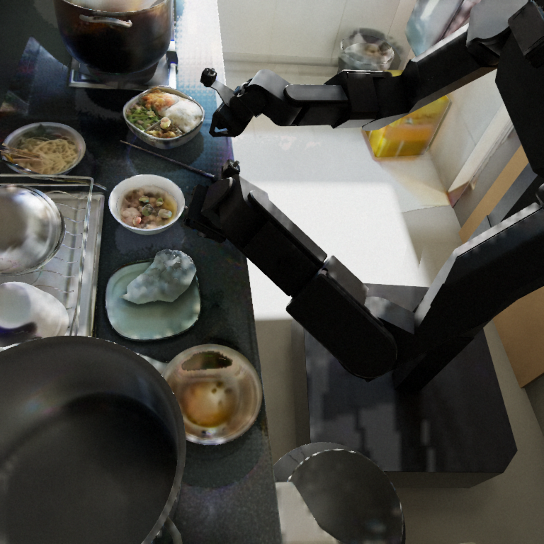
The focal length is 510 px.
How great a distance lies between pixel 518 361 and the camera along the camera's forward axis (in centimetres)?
187.5

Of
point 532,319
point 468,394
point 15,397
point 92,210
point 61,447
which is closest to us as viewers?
point 15,397

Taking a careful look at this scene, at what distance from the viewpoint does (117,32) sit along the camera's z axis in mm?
1150

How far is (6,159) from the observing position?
1.084 metres

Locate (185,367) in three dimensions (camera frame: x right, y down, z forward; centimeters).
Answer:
(-15.2, 16.8, 90.4)

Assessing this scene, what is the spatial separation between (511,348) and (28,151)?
5.658ft

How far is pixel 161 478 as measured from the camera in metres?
0.822

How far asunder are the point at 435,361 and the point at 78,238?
93.4cm

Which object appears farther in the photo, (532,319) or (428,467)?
(532,319)

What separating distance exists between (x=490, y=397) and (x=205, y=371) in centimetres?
102.1

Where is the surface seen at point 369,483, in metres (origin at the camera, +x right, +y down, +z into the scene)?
(0.240, 0.521, 1.262)

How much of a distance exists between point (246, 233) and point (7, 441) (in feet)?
1.627

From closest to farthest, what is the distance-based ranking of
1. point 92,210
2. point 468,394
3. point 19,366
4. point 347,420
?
point 19,366
point 92,210
point 347,420
point 468,394

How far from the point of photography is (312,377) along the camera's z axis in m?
1.503

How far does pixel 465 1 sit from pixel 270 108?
153.4cm

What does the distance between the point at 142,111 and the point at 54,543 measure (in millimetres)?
921

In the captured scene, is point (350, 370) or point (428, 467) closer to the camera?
point (350, 370)

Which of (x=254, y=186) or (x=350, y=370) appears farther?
(x=254, y=186)

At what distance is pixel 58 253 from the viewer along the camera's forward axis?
102.5cm

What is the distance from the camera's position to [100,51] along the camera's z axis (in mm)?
1185

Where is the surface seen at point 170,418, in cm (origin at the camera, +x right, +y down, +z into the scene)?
(-14.6, 21.1, 73.4)

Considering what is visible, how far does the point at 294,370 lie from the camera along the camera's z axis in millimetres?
1704

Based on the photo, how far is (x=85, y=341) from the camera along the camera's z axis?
689 millimetres
